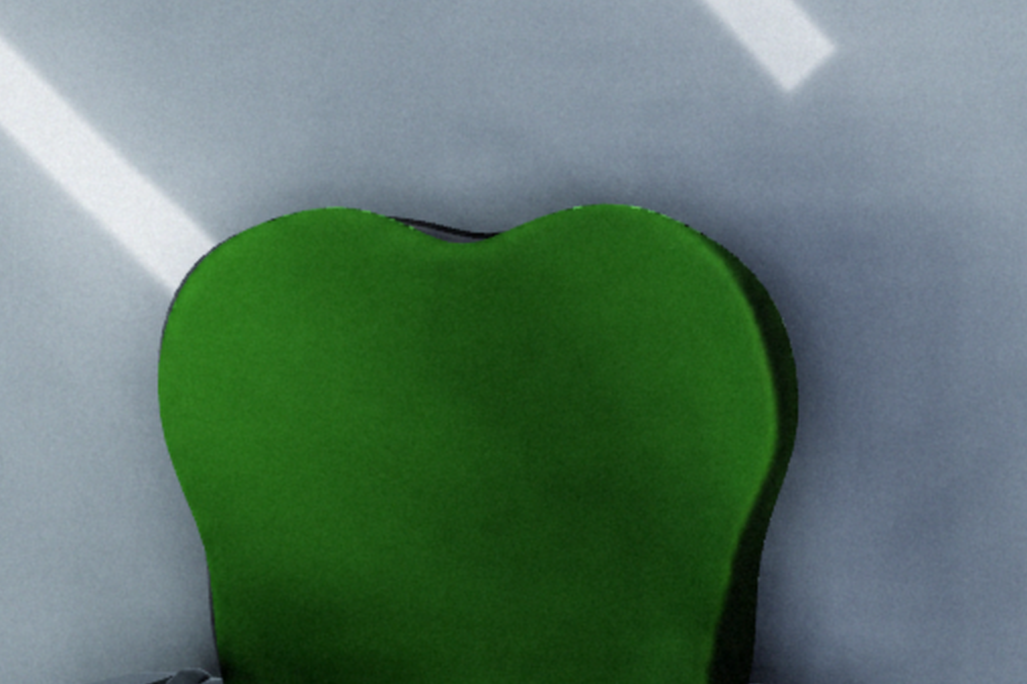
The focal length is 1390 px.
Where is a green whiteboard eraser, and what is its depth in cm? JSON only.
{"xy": [462, 533], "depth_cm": 8.7}
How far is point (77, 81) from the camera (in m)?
0.099
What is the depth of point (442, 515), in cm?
8.6
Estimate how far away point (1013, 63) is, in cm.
9.8
